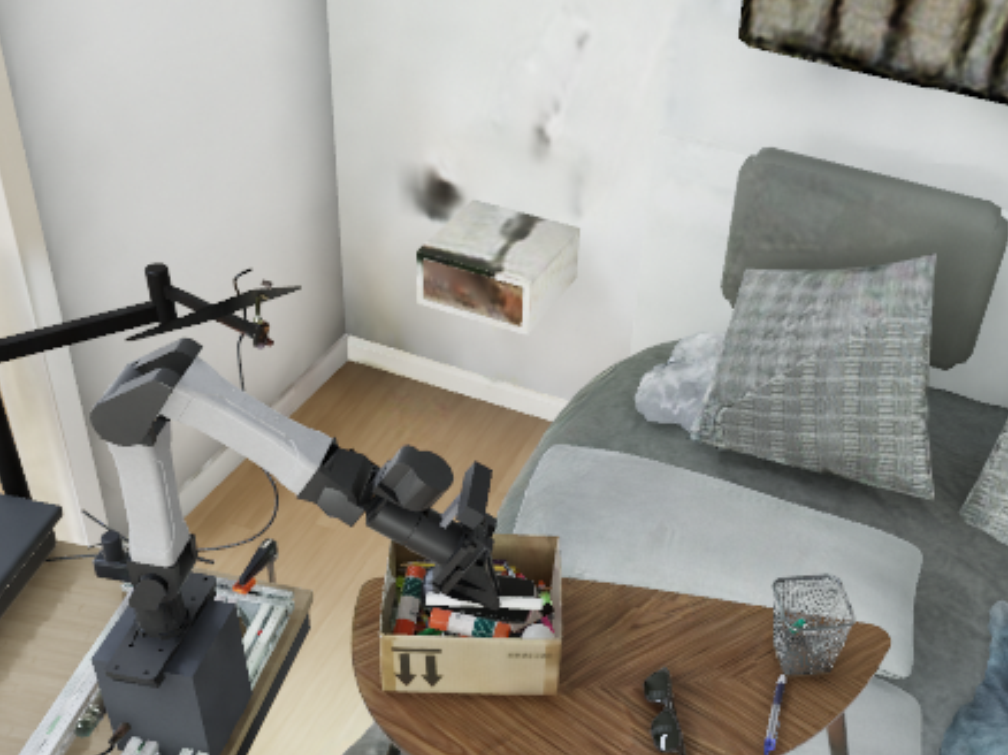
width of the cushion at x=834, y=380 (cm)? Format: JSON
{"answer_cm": 46}
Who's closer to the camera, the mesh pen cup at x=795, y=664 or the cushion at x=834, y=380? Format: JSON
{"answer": "mesh pen cup"}
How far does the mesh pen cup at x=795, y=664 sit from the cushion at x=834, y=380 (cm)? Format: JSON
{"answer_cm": 105}
